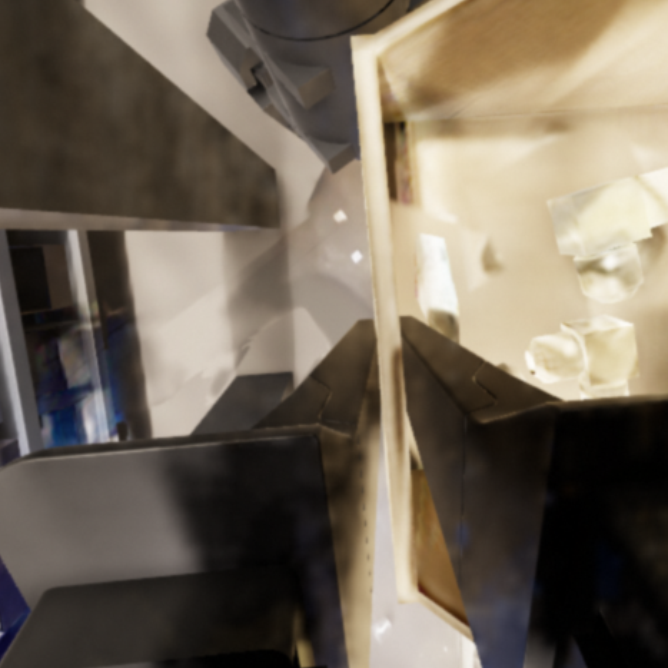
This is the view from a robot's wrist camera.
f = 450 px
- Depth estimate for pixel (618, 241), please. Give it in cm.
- 12.4 cm.
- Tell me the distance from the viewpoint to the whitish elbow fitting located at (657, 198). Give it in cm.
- 12.1 cm.
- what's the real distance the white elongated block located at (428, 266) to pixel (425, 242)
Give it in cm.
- 0.8 cm.
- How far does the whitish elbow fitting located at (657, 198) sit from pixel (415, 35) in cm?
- 9.4 cm.
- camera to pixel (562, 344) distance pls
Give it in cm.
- 13.8 cm.
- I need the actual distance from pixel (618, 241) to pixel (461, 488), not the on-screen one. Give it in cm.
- 10.1 cm.
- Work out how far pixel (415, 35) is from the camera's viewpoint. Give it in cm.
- 7.9 cm.
